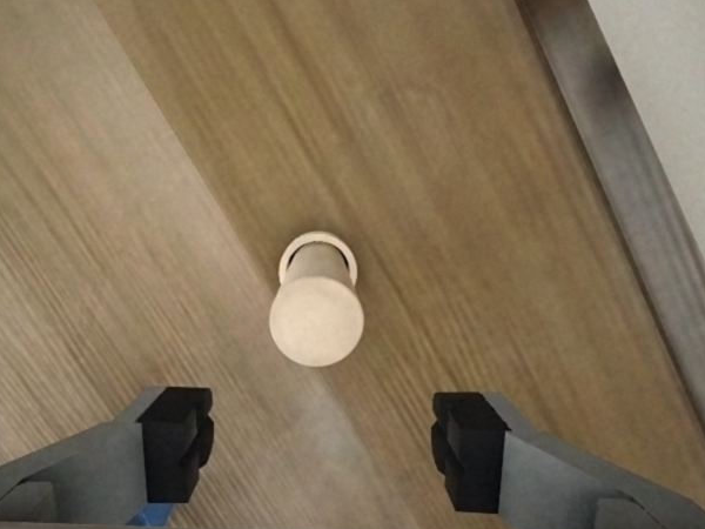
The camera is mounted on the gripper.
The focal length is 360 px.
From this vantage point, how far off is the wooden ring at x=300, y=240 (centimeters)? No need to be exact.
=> The depth is 18 cm.
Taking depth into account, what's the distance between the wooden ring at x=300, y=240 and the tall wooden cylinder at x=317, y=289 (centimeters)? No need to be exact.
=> I get 8 cm.
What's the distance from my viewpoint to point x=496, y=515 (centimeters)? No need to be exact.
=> 24 cm.
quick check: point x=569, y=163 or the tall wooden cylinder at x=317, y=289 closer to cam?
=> The tall wooden cylinder at x=317, y=289 is nearer the lens.
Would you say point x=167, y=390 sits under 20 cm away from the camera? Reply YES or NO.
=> YES
